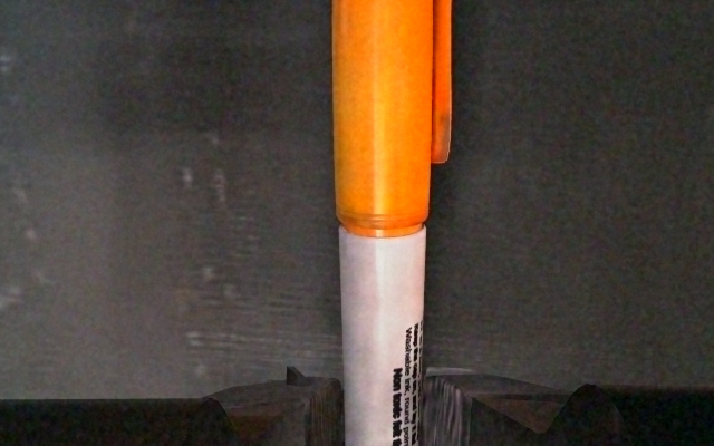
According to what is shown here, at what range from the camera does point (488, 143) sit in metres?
0.15

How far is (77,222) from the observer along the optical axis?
0.471 feet

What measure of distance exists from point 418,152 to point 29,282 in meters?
0.08

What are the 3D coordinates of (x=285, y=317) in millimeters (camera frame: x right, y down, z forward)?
(-13, 17, 150)

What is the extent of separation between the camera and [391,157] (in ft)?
0.35

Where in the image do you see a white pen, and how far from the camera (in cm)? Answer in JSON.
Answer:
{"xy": [397, 271], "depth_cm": 11.2}

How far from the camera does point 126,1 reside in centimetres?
13.6

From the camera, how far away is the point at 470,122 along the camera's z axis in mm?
145

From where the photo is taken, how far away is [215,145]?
0.14 metres

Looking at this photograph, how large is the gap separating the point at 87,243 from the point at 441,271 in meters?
0.06

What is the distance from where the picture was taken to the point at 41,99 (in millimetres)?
139

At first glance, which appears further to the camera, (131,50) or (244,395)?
(131,50)

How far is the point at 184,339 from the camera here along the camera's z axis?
149mm

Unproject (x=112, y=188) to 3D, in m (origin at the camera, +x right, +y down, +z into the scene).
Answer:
(-0.043, -0.006, 0.143)

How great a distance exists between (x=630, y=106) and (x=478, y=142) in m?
0.03

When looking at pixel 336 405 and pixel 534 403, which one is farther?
pixel 336 405

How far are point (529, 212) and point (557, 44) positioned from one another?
3.0 centimetres

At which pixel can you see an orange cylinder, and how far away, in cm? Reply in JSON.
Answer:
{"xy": [401, 83], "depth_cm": 10.4}

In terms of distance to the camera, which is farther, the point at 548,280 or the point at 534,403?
the point at 548,280
